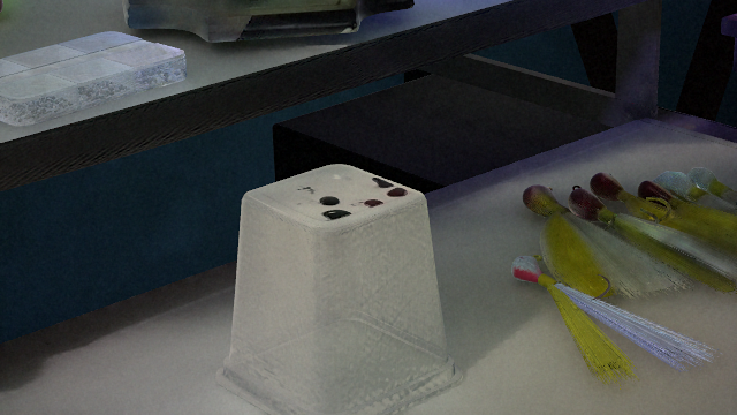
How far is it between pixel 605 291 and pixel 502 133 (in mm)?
349

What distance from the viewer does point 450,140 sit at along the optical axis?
952 millimetres

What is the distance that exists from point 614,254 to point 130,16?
236 mm

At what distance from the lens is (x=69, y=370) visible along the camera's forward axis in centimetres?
58.7

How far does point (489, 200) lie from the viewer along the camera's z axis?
74.1 cm

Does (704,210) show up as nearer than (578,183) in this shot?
Yes

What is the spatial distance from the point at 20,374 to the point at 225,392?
84mm

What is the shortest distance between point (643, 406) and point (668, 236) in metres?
0.14

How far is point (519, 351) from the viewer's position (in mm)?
593

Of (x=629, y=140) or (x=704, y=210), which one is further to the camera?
(x=629, y=140)

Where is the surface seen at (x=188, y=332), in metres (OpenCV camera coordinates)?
(-0.074, 0.051, 0.615)

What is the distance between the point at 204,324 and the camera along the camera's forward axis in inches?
24.46

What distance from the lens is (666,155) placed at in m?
0.79

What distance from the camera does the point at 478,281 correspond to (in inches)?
25.73

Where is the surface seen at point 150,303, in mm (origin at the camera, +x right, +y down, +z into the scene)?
(-93, 41, 641)

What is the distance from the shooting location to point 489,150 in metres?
0.93

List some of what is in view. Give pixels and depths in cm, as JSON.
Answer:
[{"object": "upturned plastic tub", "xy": [349, 315], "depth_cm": 52.8}, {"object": "fishing lure", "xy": [682, 250], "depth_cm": 66.1}, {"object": "clear compartment box", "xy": [69, 85], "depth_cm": 56.2}, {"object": "yellow lure", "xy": [576, 256], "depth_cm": 65.5}]
